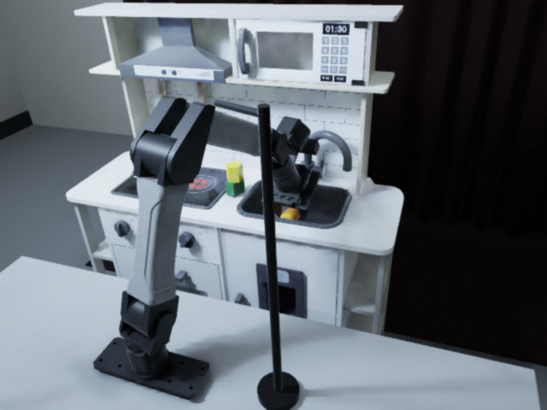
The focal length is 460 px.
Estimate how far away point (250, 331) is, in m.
0.89
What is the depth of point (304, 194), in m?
1.02
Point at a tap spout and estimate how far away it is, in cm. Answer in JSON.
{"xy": [348, 166], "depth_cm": 105.6}
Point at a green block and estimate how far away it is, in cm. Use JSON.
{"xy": [233, 188], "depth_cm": 108.3}
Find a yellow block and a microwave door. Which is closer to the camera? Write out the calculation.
Yellow block: at (236, 169), depth ≈ 106.6 cm
Microwave door: at (280, 57), depth ≈ 96.8 cm
Depths: 96.8 < 106.6
Closer: microwave door
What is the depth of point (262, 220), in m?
1.01
